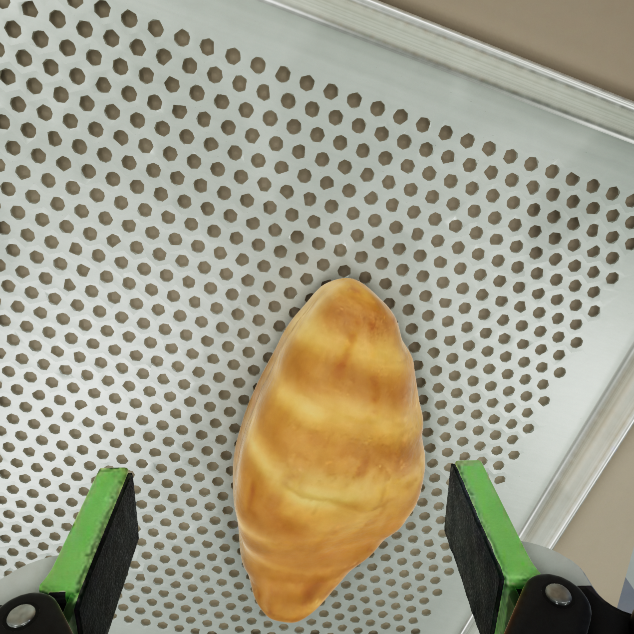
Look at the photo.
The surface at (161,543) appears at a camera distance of 249 mm.
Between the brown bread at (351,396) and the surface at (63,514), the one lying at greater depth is the surface at (63,514).
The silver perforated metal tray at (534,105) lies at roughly 182 mm from the camera.
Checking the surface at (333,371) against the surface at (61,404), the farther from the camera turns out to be the surface at (61,404).
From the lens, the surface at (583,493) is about 232 mm away.
